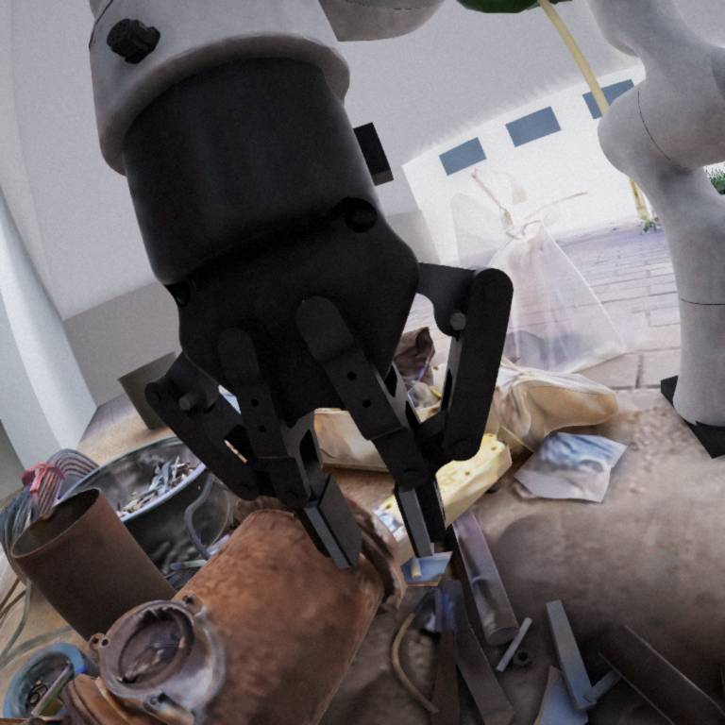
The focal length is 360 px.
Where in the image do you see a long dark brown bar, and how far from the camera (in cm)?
(627, 657), 11.6 cm

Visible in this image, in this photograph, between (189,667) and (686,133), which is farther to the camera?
(686,133)

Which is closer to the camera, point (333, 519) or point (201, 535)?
point (333, 519)

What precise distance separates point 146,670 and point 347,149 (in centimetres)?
24.6

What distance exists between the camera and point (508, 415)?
38.2 cm

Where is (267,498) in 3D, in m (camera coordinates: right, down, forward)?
(-0.069, 0.100, 0.242)

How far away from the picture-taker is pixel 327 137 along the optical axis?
77 mm

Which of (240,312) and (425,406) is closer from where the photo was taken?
(240,312)

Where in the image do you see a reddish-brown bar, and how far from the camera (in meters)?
(445, 682), 0.176 meters

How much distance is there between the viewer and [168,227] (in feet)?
0.239

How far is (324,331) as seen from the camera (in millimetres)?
93

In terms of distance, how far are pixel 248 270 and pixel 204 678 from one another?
19.2 centimetres

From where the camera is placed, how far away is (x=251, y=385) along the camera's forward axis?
103 mm

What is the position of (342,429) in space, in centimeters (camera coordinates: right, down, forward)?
(-3.0, 9.9, 52.5)

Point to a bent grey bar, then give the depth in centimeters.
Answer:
[472, 663], 18.4 centimeters

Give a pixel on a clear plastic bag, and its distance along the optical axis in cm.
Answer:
(550, 282), 51.3 cm

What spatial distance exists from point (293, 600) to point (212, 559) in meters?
0.070

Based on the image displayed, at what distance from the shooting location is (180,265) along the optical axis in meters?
0.079

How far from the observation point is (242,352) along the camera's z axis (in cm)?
9.8

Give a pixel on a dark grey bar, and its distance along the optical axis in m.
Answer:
(576, 670), 0.138 m

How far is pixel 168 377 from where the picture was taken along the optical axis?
0.122m

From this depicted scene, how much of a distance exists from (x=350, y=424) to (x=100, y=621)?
0.407 m
